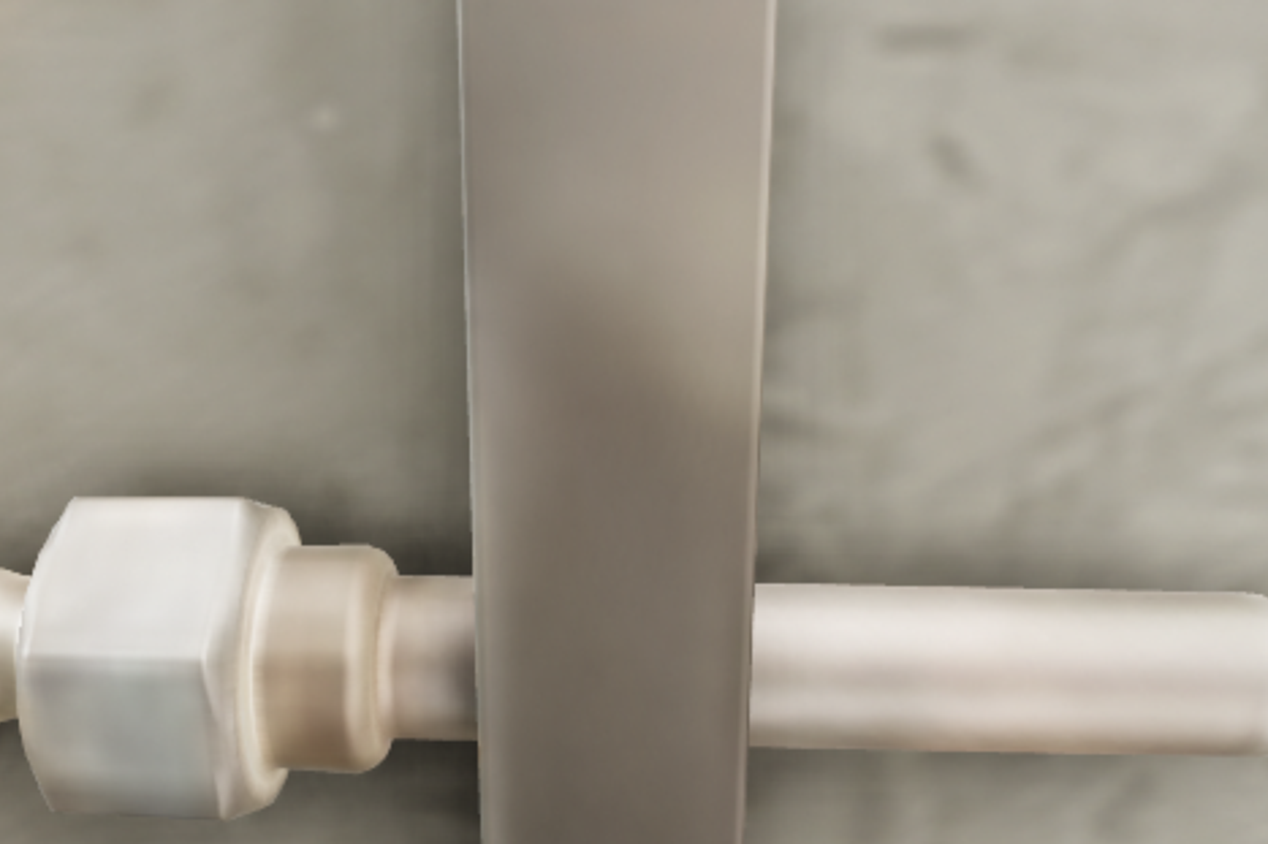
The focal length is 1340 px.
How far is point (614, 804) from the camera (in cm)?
10.2
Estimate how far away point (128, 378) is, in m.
0.122
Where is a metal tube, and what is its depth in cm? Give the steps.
Location: (177, 674)
Edges: (86, 496), (86, 814)
Size in the image = 814 − 496 = 318 px
Actual size ≈ 2.4 cm
Distance from the camera = focal length × actual size ÷ size in the image = 1340 × 2.4 ÷ 318 = 10.1 cm
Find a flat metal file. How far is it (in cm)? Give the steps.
Location: (631, 120)
Edges: (470, 453), (759, 453)
Size in the image = 759 − 470 = 289 px
Actual size ≈ 2.0 cm
Distance from the camera = focal length × actual size ÷ size in the image = 1340 × 2.0 ÷ 289 = 9.3 cm
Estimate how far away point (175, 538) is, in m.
0.103
